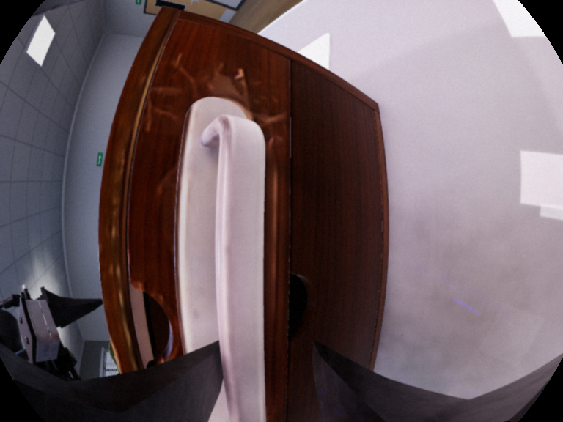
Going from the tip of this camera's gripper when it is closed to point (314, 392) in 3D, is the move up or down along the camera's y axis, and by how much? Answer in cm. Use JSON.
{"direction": "down", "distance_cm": 8.3}

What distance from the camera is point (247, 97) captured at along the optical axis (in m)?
0.11

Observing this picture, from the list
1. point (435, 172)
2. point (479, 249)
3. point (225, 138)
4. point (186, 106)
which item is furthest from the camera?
point (435, 172)

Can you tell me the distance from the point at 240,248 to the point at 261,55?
0.12 m

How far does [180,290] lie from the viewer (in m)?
0.08

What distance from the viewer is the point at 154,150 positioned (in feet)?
0.26

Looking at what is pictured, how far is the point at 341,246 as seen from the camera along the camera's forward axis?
14.4 centimetres

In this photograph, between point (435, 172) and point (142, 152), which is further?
point (435, 172)

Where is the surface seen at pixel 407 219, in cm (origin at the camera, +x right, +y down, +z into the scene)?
(11.2, 0.7, 17.2)

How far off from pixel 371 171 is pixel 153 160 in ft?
0.53

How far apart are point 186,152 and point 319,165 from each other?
82 millimetres

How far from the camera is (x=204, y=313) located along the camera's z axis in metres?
0.09

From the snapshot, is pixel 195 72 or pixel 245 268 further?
pixel 195 72

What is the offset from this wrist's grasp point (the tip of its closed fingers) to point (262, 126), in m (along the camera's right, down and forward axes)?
(-0.005, -0.102, 0.040)

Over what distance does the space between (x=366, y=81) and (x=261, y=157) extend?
21.7cm

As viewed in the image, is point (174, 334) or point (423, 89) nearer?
point (174, 334)

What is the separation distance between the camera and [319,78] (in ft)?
0.47

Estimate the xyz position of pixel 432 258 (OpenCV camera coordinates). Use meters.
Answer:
(0.126, 0.039, 0.150)

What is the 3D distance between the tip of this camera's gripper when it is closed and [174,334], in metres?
0.04

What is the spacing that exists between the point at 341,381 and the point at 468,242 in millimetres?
155

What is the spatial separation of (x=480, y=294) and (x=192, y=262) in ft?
0.64

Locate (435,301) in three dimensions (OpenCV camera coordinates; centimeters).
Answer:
(13.0, 7.6, 14.1)

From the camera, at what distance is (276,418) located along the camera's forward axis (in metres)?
0.10

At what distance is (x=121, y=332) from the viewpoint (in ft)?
0.21

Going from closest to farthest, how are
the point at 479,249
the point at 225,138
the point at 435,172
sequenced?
1. the point at 225,138
2. the point at 479,249
3. the point at 435,172

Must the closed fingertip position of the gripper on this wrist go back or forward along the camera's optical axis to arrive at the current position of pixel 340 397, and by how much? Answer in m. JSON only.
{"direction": "back", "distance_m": 0.032}

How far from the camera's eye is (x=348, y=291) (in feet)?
0.49
